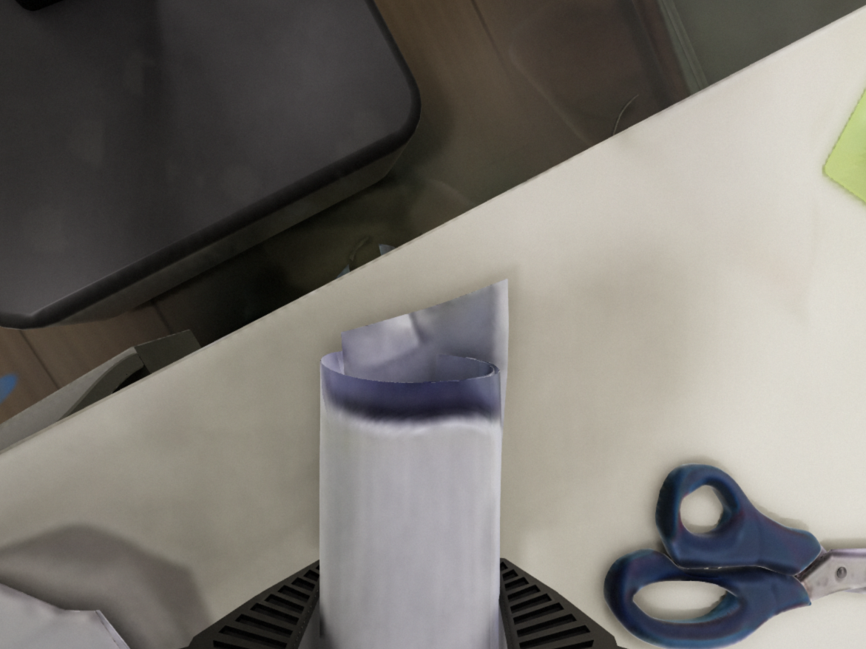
| the blue handled scissors at pixel (748, 554) forward distance from tips along the gripper's pointing direction | 0.070 m |
| the blue handled scissors at pixel (748, 554) side relative to gripper (left/right) | right |
